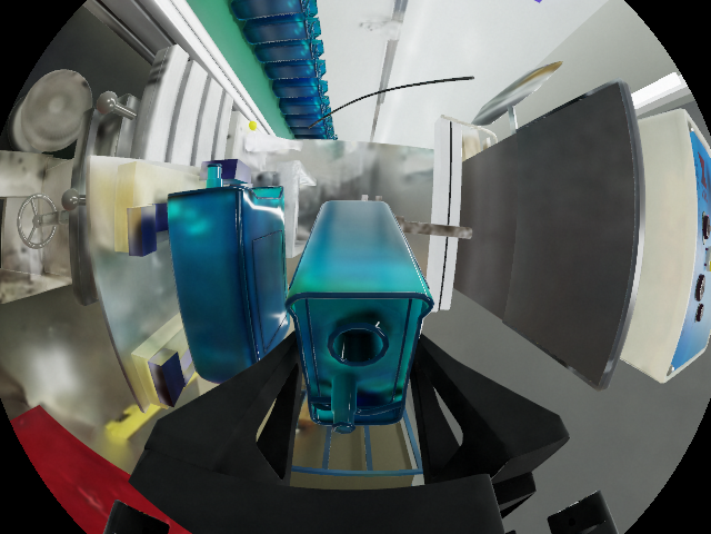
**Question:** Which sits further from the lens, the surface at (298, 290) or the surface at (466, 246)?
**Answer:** The surface at (466, 246)

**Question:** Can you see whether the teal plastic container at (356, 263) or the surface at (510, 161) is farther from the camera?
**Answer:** The surface at (510, 161)

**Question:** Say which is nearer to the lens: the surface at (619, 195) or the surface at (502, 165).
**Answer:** The surface at (619, 195)

